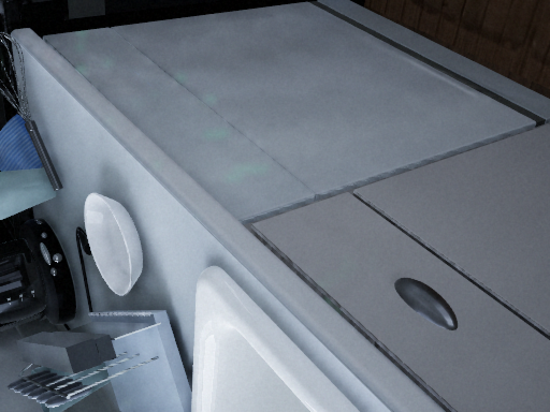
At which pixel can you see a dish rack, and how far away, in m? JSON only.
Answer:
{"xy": [143, 381], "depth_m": 1.007}

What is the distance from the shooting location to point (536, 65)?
4.526 feet

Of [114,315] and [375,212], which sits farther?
[114,315]

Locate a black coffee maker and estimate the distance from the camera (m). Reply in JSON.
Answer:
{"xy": [46, 249], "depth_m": 1.256}

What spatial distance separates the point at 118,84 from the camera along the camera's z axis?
42.74 inches

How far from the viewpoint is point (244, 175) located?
2.959 feet

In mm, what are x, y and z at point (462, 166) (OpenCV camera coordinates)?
(271, -57, 971)

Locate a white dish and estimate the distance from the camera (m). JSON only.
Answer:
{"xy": [120, 241], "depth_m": 0.993}

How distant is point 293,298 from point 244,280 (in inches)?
2.95

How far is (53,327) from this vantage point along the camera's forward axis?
4.778ft

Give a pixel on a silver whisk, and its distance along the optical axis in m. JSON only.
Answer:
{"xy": [54, 182], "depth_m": 1.163}

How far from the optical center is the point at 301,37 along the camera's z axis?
53.15 inches

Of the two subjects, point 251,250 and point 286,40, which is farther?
point 286,40

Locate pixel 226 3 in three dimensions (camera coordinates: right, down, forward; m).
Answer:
(-0.106, -0.439, 1.455)

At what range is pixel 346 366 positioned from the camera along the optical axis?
1.987 feet

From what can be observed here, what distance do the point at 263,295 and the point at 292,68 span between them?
62.6 cm

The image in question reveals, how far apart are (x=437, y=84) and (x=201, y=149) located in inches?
20.16

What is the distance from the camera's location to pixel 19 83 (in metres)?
1.225

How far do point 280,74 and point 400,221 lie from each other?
0.455 meters

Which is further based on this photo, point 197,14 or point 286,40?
point 197,14

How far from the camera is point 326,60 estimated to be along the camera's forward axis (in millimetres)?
1263
